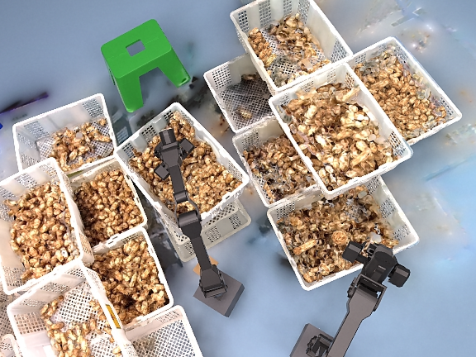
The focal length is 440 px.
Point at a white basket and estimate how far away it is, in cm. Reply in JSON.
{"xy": [379, 116], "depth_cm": 168.1}
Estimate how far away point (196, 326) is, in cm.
184.1
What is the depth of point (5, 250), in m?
1.816
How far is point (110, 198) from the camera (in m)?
1.969
